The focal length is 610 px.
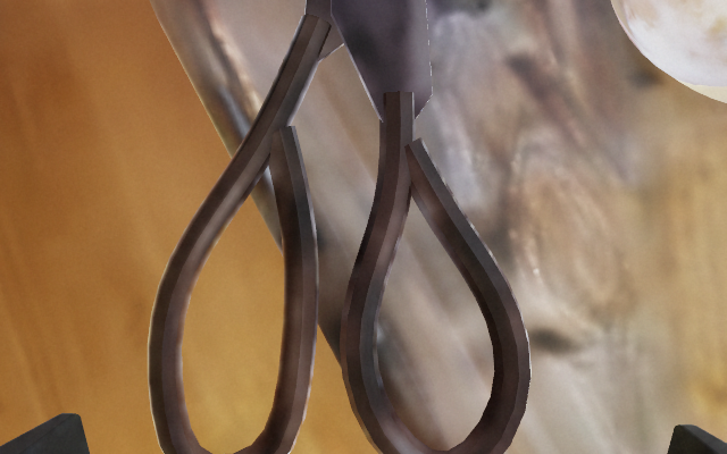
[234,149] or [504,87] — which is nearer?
[234,149]

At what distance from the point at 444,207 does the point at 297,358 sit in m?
0.043

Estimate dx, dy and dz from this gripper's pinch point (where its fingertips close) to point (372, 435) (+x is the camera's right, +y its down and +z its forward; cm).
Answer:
(0.0, 0.4, 1.6)

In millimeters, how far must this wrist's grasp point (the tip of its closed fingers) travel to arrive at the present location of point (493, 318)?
36

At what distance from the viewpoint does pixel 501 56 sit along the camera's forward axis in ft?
0.605

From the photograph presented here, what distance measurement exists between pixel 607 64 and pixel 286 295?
0.121 meters

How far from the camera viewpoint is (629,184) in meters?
0.179

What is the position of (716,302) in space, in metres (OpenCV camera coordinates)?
(0.101, 0.022, 0.175)

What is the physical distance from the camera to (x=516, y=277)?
0.592 feet

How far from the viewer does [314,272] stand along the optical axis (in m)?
0.126

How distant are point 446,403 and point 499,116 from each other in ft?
0.287

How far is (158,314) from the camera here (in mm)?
125

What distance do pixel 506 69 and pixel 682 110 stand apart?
5.2 centimetres

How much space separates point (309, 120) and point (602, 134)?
0.087 metres

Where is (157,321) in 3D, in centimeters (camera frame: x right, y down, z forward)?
(-4.2, 1.9, 12.5)

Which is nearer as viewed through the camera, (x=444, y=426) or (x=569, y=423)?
(x=444, y=426)

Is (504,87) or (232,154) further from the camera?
(504,87)

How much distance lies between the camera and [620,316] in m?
0.177

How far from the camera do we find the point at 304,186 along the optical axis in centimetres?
12.7

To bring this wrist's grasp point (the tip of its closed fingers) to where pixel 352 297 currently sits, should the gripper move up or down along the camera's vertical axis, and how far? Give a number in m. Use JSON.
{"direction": "up", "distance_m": 0.023}

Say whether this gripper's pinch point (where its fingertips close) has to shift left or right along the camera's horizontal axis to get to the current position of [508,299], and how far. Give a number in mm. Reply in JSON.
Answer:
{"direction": "right", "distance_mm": 27}

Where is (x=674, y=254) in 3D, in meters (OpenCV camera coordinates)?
(0.089, 0.008, 0.177)

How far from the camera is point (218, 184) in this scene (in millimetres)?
128

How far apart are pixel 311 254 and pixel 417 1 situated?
0.188 feet

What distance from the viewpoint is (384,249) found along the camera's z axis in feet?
0.404
